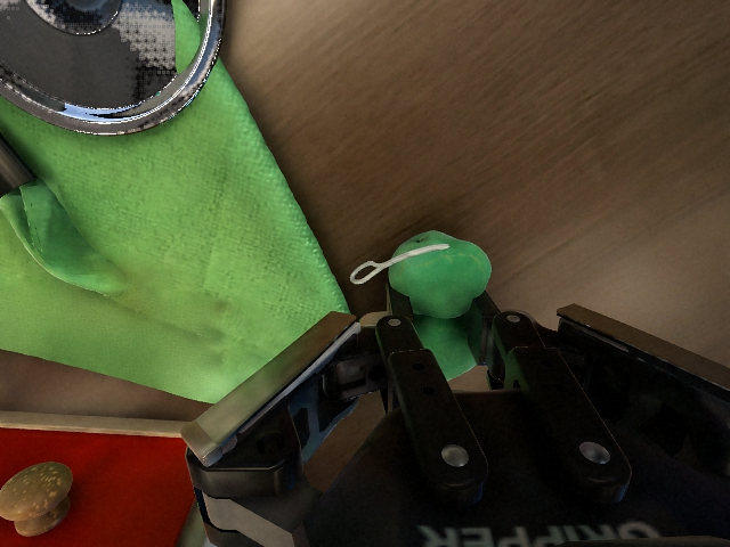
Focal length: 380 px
does point x=219, y=11 sit closer to the lens than point x=167, y=516 does -> Yes
How far off is point x=465, y=475 from whoever took this picture? -> Around 6.6 cm
Let me know the depth of point x=446, y=128. -> Around 15.3 cm
what is distance between point x=363, y=538 and point x=504, y=31 -> Around 16.3 cm
Does point x=363, y=538 lie beyond 2.6 cm of the camera? -> Yes
How far is point x=167, y=75 from me, looking through this camera? -> Around 13.8 cm
